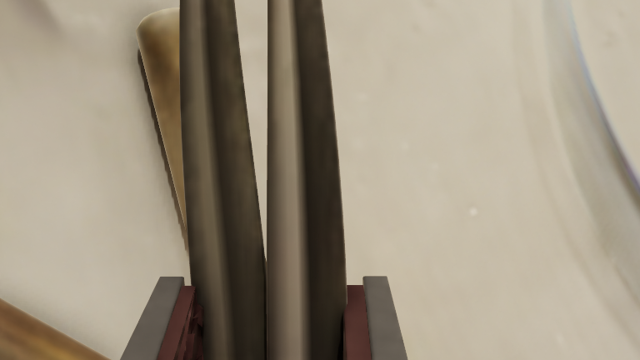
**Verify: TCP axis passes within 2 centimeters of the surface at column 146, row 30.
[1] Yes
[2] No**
[2] No

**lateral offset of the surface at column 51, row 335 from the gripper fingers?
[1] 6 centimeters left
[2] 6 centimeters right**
[1] 6 centimeters left

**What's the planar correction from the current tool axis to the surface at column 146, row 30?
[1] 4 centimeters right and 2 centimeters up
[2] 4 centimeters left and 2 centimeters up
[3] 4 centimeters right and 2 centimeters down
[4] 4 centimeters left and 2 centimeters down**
[2] 4 centimeters left and 2 centimeters up

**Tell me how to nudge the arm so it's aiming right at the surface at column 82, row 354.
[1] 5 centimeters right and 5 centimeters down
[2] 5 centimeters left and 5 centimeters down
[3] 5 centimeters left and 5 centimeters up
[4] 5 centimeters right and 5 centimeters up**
[2] 5 centimeters left and 5 centimeters down

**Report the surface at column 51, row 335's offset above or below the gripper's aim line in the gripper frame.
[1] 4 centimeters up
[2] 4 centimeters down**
[2] 4 centimeters down

